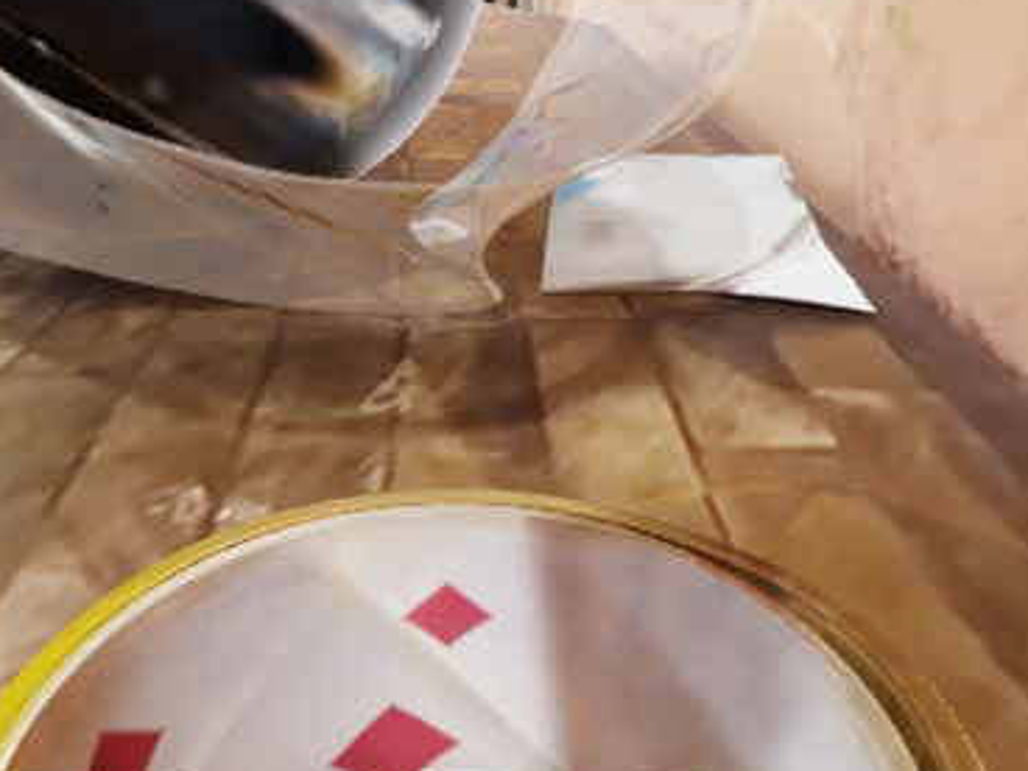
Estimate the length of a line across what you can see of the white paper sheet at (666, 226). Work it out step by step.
True size ≈ 9.7 cm
Opposite edges: (550, 219), (821, 236)
Size in the image = √((821 − 550)² + (236 − 219)²) = 272 px
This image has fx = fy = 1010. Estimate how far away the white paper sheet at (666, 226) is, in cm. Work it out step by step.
Depth = focal length × true size ÷ size in the image = 1010 × 9.7 ÷ 272 = 36.0 cm
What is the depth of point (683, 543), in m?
0.120
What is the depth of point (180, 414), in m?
0.249
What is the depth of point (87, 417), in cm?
24.8
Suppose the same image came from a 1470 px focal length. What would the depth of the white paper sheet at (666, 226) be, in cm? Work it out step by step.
Depth = focal length × true size ÷ size in the image = 1470 × 9.7 ÷ 272 = 52.4 cm
